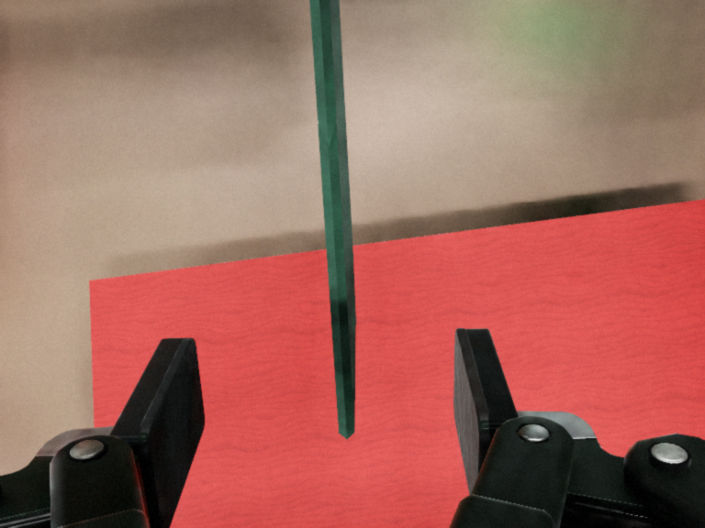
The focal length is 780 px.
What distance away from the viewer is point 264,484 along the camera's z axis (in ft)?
1.776

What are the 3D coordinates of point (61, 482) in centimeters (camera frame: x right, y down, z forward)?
(-4.2, 3.1, 11.1)

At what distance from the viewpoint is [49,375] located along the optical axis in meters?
0.641

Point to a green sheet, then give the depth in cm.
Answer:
(344, 392), 19.0 cm

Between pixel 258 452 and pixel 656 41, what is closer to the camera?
pixel 258 452

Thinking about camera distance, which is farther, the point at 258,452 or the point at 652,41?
the point at 652,41

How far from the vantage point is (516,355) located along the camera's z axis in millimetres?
565

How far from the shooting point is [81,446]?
0.118 m

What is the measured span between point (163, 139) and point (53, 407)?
9.91 inches

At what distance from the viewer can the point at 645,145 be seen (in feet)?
2.277

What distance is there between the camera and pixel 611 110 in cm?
70.5

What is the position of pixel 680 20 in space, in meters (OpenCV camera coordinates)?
(0.310, -0.230, 0.732)

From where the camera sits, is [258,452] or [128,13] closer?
[258,452]

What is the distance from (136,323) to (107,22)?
1.081 feet

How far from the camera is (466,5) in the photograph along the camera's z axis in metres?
0.741

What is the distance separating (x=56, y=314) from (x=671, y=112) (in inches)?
22.50

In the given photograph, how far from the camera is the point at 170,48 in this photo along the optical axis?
73.3 centimetres

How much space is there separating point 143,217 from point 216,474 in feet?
0.819
